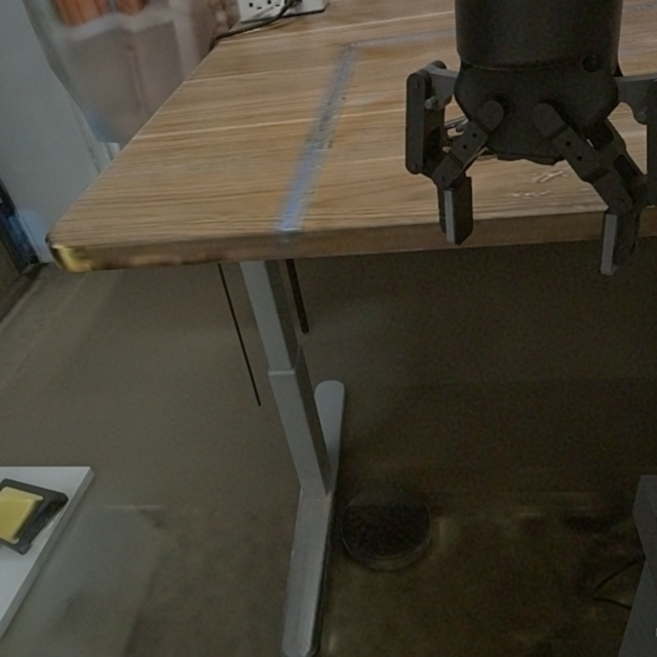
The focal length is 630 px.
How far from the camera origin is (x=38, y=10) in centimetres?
105.7

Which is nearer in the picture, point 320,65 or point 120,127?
point 320,65

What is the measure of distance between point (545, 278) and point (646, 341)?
0.345m

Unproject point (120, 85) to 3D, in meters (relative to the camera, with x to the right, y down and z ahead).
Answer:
(-0.361, -0.422, 1.100)

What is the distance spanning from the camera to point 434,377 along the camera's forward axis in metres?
1.561

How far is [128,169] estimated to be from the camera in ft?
2.015

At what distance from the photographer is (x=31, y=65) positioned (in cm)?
186.9

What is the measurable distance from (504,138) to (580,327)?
1401mm

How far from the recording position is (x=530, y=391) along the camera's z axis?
1476mm

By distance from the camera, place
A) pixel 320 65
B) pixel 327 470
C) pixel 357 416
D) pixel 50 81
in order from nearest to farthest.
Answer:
pixel 320 65, pixel 327 470, pixel 357 416, pixel 50 81

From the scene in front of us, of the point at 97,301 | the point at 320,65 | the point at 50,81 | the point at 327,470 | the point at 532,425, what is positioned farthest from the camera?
the point at 97,301

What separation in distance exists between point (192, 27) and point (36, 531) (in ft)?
3.399

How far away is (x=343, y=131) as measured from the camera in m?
0.604

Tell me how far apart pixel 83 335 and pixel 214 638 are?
1.106 meters

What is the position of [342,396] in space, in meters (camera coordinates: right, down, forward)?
(0.033, 0.163, 1.517)

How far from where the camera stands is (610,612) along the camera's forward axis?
106.5 centimetres

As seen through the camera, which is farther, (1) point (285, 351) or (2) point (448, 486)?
(2) point (448, 486)

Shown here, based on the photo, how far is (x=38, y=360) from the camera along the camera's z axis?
6.138 feet

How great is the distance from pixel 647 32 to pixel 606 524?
870mm

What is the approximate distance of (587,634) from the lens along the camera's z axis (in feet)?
3.421

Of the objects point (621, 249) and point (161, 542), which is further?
point (161, 542)

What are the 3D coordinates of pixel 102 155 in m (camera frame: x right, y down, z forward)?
(-0.726, -0.555, 2.032)

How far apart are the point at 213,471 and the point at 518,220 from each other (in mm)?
1143
